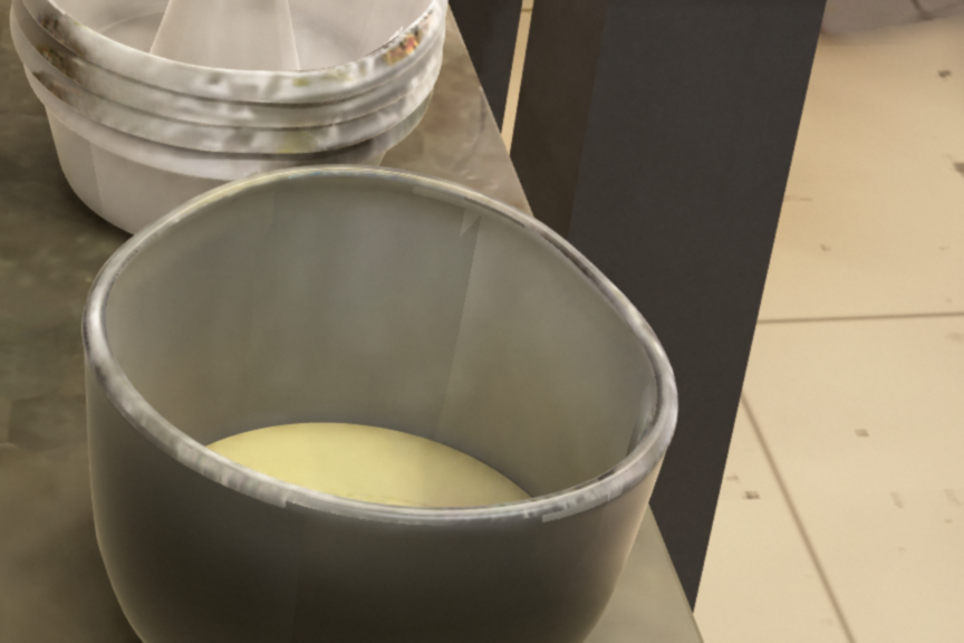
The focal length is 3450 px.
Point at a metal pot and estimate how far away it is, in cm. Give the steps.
Pixel: (296, 447)
Edges: (86, 403), (677, 403)
Size in pixels = 677 - 86 = 591 px
Real size ≈ 21.6 cm
Distance = focal length · real size / size in pixels = 3450 · 21.6 / 591 = 126.1 cm
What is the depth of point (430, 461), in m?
1.401
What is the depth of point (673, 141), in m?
2.090
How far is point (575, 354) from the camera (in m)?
1.355
